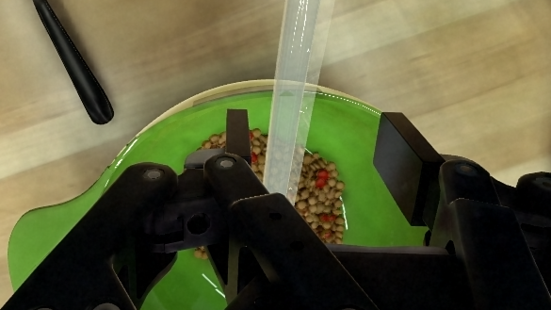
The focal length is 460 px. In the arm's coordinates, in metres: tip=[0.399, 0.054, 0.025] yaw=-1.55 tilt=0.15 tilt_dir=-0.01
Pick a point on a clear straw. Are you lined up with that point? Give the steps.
Clear straw: at (288, 113)
Where the gripper would land: (294, 113)
Offset right in the picture: about -0.003 m
Offset up in the picture: about 0.000 m
Picture right, in the arm's axes = (cos(yaw), sin(yaw)) = (cos(-1.55), sin(-1.55)) = (0.021, -1.000)
Picture up, in the arm's axes = (-sin(yaw), cos(yaw)) = (1.000, 0.021)
Move = offset right * picture right + offset up * picture up = -0.003 * (0.021, -1.000) + 0.000 * (1.000, 0.021) = (0.000, 0.003) m
Target = tip + move = (0.399, 0.054) + (0.000, 0.003) = (0.399, 0.057) m
Distance to move = sqrt(0.000^2 + 0.003^2) = 0.003 m
Lined up (within 0.02 m)? 0.003 < 0.02, so yes
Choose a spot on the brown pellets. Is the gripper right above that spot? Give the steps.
Brown pellets: at (325, 188)
Where the gripper would land: (294, 113)
Offset right in the picture: about 0.038 m
Offset up in the picture: about -0.070 m
Picture right, in the arm's axes = (cos(yaw), sin(yaw)) = (cos(-1.55), sin(-1.55)) = (0.021, -1.000)
Picture up, in the arm's axes = (-sin(yaw), cos(yaw)) = (1.000, 0.021)
Move = offset right * picture right + offset up * picture up = 0.038 * (0.021, -1.000) + (-0.070) * (1.000, 0.021) = (-0.069, -0.039) m
Target = tip + move = (0.399, 0.054) + (-0.069, -0.039) = (0.330, 0.015) m
Distance to move = sqrt((-0.069)^2 + (-0.039)^2) = 0.079 m
Lined up (within 0.02 m)? 0.079 >= 0.02, so no
